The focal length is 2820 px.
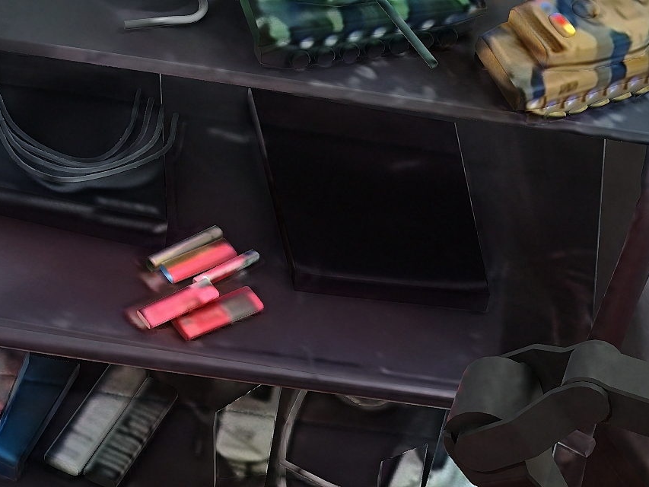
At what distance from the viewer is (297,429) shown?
2.877m

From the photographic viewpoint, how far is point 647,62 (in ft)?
8.246

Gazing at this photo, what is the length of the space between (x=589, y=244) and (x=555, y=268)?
5.2 cm

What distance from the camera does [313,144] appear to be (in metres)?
2.780

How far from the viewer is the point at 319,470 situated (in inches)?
111.94

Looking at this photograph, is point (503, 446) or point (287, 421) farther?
point (287, 421)

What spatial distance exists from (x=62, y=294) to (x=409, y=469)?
0.422 m

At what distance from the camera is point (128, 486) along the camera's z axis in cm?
280.4

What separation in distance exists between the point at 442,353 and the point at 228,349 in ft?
0.664

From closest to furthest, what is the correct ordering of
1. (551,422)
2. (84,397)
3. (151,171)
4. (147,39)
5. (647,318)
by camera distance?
(551,422)
(147,39)
(151,171)
(84,397)
(647,318)

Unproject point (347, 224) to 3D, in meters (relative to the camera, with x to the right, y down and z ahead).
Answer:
(0.022, -0.019, 2.707)

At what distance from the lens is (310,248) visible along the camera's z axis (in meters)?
2.678

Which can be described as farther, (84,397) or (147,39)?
(84,397)

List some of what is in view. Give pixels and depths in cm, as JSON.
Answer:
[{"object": "pink lighter", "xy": [157, 314], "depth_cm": 260.1}, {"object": "black box", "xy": [379, 198], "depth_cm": 273.7}, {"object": "dark flat block", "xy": [108, 473], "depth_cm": 278.1}, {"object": "blue folder", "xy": [56, 377], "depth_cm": 285.9}, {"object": "camouflage toy tank", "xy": [546, 56], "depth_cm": 246.4}]

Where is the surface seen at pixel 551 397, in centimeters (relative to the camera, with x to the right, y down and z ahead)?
(15.6, 10.6, 193.9)

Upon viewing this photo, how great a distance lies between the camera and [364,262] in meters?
2.674

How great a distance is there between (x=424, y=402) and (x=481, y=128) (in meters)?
0.372

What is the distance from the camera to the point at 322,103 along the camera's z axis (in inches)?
111.23
